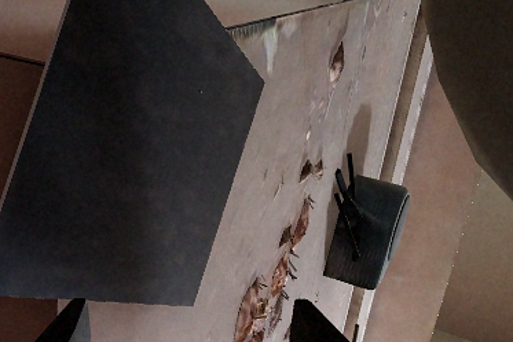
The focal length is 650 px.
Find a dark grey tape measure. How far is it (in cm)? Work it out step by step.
Location: (363, 258)
Opposite edges: (348, 284), (374, 178)
Size in the image = sqrt((374 - 348)**2 + (284 - 178)**2) = 109 px
True size ~ 8.3 cm
Distance from the camera = focal length * true size / size in the image = 650 * 8.3 / 109 = 49.5 cm
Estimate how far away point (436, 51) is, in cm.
2.9
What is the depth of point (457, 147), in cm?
65.1
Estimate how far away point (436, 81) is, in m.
0.639
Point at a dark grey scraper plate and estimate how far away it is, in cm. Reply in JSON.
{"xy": [112, 83], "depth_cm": 15.8}
